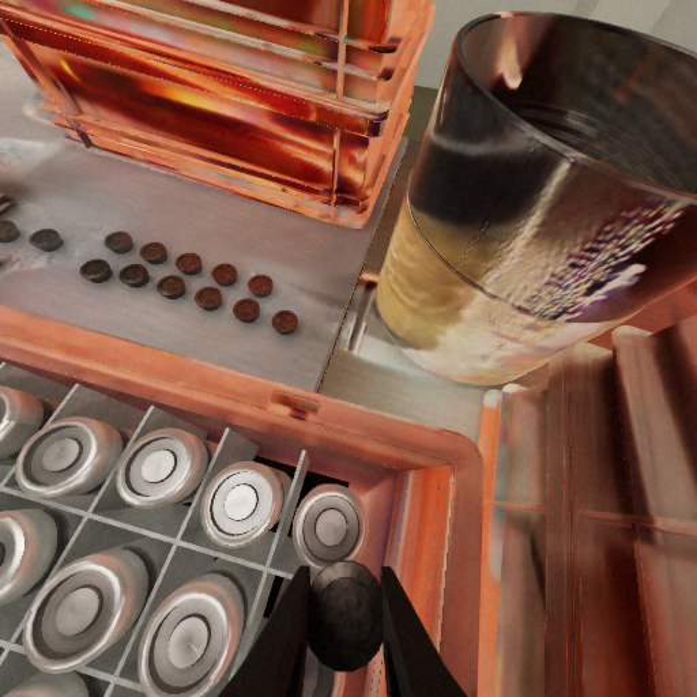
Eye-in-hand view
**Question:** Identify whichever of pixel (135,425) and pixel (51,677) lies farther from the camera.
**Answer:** pixel (135,425)

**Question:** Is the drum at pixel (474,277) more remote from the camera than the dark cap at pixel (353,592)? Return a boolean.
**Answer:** true

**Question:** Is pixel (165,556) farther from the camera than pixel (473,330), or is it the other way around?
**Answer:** pixel (473,330)

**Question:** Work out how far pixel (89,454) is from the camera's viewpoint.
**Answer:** 119 mm

